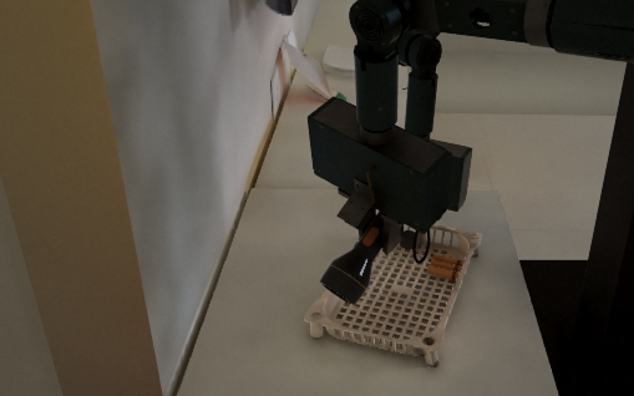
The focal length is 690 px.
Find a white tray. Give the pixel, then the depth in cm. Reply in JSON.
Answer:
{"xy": [468, 248], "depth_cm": 102.2}

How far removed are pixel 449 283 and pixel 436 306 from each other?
0.059 metres

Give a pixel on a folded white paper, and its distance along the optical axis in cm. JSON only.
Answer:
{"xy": [304, 65], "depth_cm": 159.7}

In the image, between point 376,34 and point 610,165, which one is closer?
point 376,34

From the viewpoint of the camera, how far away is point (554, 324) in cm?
112.1

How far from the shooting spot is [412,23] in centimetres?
60.1

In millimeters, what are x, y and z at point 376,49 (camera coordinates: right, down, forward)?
(53, -131, 604)

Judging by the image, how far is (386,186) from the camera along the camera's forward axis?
2.274ft

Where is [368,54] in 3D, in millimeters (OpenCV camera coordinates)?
(46, -128, 615)

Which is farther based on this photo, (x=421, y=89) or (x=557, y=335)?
(x=557, y=335)

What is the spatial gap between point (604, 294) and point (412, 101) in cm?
38.7

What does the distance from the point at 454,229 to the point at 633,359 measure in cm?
31.6

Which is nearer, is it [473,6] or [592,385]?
[473,6]

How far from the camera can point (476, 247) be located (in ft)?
3.326

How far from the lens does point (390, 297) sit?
0.965 metres

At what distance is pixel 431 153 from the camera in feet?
2.174

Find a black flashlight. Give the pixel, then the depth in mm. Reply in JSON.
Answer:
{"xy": [353, 268], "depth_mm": 764}

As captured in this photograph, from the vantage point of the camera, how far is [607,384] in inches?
38.48

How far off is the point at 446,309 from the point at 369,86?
382 mm

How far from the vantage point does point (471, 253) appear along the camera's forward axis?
3.281 ft
